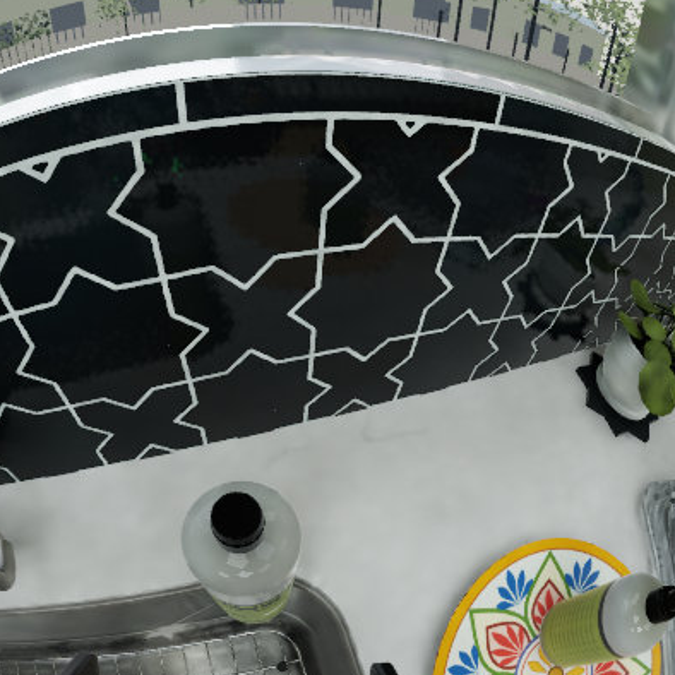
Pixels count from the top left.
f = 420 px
[INFO] nearer to lens (the potted plant at column 655, row 365 / the dish soap bottle at column 225, row 573): The dish soap bottle.
[INFO] nearer to lens (the black star-shaped slab at column 631, row 427 / the soap pump bottle at column 621, row 600): The soap pump bottle.
[INFO] nearer to lens (pixel column 158, row 276 / the sink grid rack at column 288, row 638): Pixel column 158, row 276.
[INFO] nearer to lens (pixel column 334, row 519 / pixel column 425, row 237): Pixel column 425, row 237.
